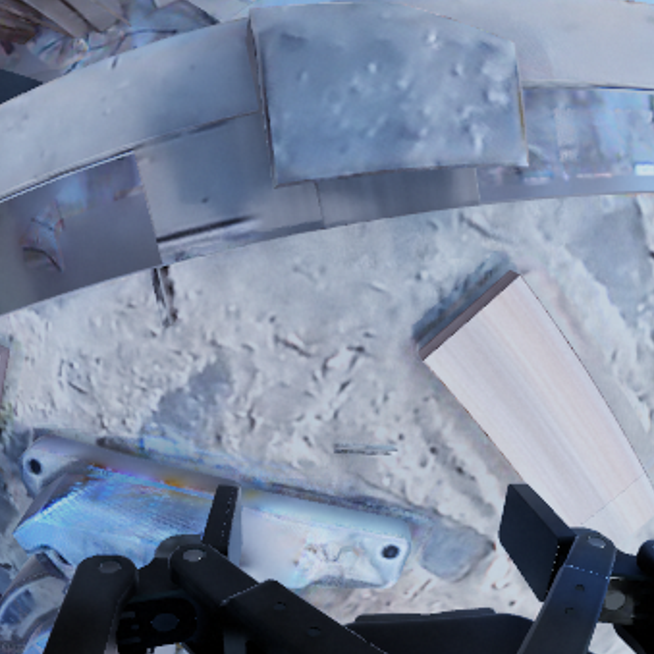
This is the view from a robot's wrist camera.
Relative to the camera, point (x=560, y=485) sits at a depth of 31.1 centimeters.
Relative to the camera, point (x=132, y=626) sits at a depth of 9.1 centimeters.
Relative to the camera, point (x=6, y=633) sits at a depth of 32.3 centimeters.
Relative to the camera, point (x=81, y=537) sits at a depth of 26.4 centimeters.
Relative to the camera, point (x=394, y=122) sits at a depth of 24.1 centimeters.
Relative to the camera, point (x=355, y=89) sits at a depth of 23.7 centimeters.
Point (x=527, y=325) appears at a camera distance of 28.5 centimeters.
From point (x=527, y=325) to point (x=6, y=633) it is 47.4 centimeters.
